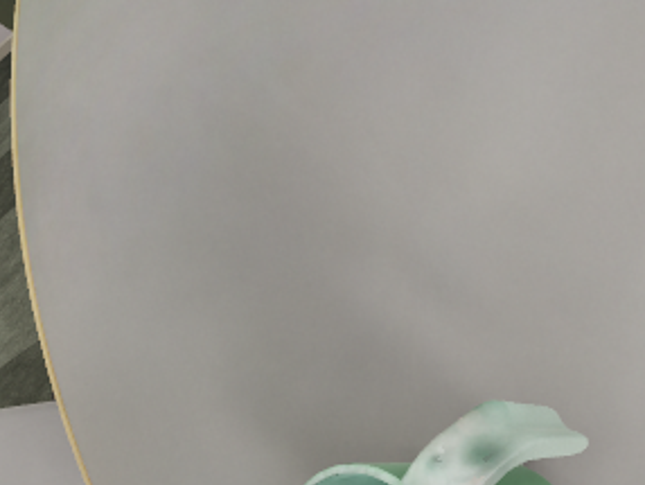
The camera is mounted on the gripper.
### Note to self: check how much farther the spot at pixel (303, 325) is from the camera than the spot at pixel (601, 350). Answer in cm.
approximately 4.4 cm

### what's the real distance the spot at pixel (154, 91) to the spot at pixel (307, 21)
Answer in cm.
approximately 10.7 cm

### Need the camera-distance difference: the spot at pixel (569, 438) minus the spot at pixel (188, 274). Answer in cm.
approximately -14.7 cm

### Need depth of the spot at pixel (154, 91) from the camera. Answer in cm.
approximately 32.4 cm

